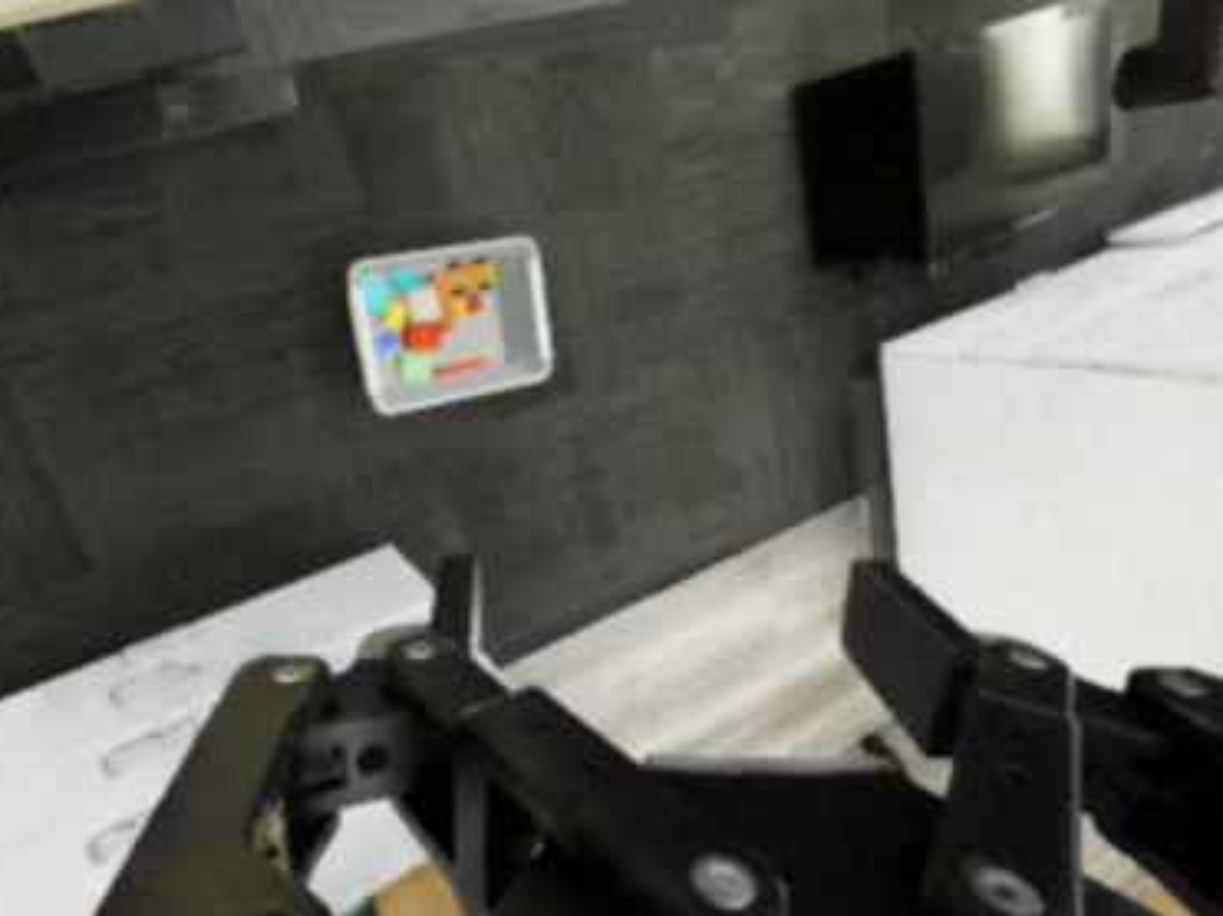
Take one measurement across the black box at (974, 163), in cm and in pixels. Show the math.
Physical span ≈ 38.4 cm
Opposite edges: (936, 43), (997, 236)
Apparent span = sqrt((997 - 936)^2 + (236 - 43)^2) = 202 px
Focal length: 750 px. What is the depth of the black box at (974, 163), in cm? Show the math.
Depth = focal length * physical span / apparent span = 750 * 38.4 / 202 = 142.6 cm
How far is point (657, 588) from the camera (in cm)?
168.3
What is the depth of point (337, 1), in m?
1.169
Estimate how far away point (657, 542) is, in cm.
165.4
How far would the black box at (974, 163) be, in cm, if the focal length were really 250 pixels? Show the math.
Depth = focal length * physical span / apparent span = 250 * 38.4 / 202 = 47.5 cm
